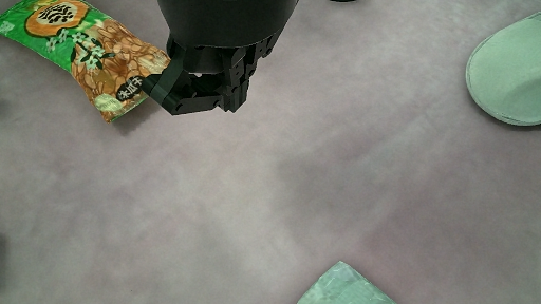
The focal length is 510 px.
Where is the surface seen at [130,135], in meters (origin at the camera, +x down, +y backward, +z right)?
(-0.015, -0.475, -0.130)

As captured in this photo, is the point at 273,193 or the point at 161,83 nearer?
the point at 161,83

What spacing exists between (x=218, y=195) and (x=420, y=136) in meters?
0.202

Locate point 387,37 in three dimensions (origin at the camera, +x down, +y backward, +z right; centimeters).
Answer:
(-12.6, -56.3, 12.8)

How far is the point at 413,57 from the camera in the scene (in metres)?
0.548

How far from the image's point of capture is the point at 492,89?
512 millimetres

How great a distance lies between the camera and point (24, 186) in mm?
441

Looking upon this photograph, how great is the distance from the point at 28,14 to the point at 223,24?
372mm

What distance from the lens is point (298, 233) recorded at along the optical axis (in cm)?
43.1

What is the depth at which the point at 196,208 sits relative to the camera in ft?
1.438

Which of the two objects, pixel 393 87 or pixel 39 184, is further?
pixel 393 87

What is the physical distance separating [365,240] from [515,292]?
4.88 inches

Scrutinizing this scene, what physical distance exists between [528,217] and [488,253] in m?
0.056

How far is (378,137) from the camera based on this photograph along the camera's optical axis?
1.604 feet

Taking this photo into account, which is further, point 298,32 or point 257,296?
point 298,32

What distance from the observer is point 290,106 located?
1.653 feet

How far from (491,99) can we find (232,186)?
0.271 m

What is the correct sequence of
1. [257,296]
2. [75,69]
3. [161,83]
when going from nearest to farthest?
[161,83] → [257,296] → [75,69]

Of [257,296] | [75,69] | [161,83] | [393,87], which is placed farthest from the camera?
[393,87]

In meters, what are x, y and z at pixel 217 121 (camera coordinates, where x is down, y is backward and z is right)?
(-0.029, -0.489, -0.051)

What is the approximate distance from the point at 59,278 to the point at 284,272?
176 millimetres

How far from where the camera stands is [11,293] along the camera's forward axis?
0.391 m

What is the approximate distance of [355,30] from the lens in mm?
566
